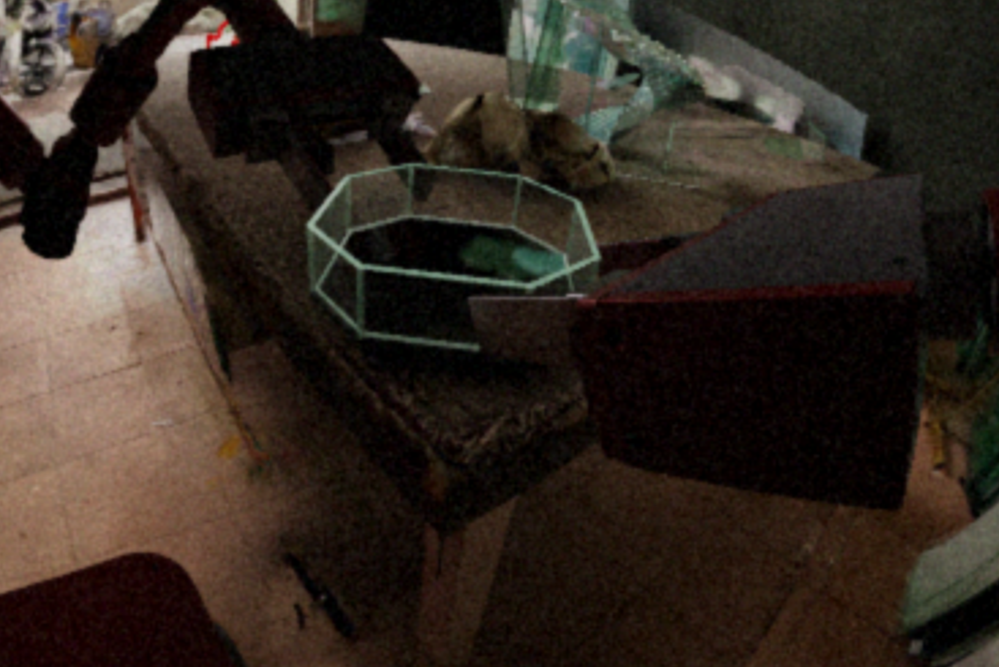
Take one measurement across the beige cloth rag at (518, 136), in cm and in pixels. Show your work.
True span ≈ 15.2 cm
Opposite edges: (441, 125), (609, 150)
Apparent span = √((609 − 441)² + (150 − 125)²) = 170 px
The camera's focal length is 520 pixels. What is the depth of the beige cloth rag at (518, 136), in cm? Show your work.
Depth = focal length × true span ÷ apparent span = 520 × 15.2 ÷ 170 = 46.5 cm
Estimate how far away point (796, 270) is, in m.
0.087
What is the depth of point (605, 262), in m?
0.249
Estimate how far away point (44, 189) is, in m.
0.453
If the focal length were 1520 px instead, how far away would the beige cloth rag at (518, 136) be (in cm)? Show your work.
Depth = focal length × true span ÷ apparent span = 1520 × 15.2 ÷ 170 = 135.9 cm
